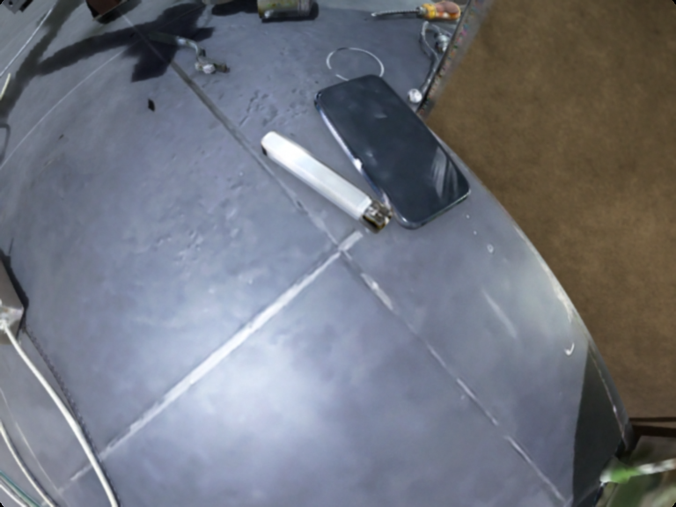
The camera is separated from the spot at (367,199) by 0.203 m.
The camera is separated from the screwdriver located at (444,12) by 0.291 m.
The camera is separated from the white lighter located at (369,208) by 0.202 m.
